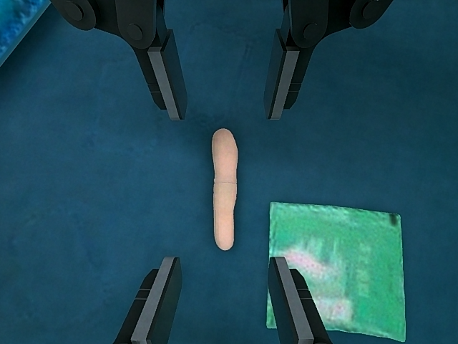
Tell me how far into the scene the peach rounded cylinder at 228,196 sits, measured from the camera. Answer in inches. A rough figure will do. 5 in.
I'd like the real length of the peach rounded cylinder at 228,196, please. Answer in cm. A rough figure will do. 5 cm.
